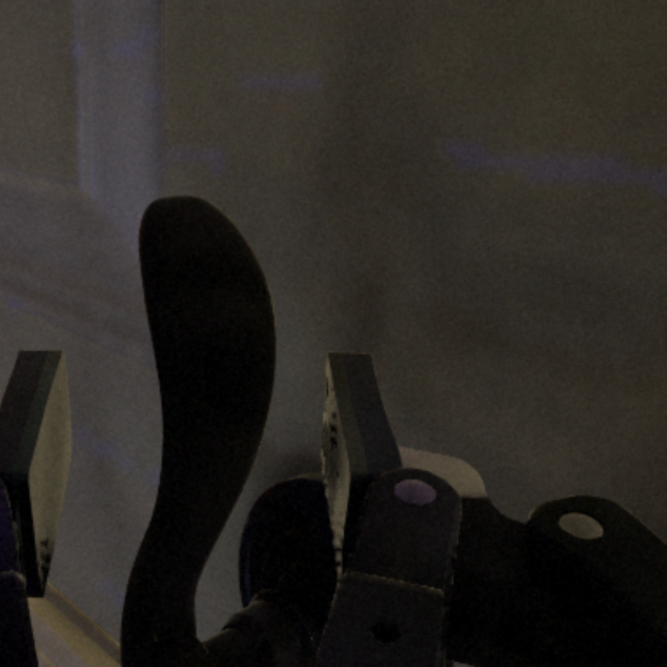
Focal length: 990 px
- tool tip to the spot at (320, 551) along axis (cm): 3
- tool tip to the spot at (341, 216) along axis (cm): 5
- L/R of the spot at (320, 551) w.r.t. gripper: right
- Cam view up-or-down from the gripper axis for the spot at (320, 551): down
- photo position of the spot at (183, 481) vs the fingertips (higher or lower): lower
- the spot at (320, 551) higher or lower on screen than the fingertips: lower
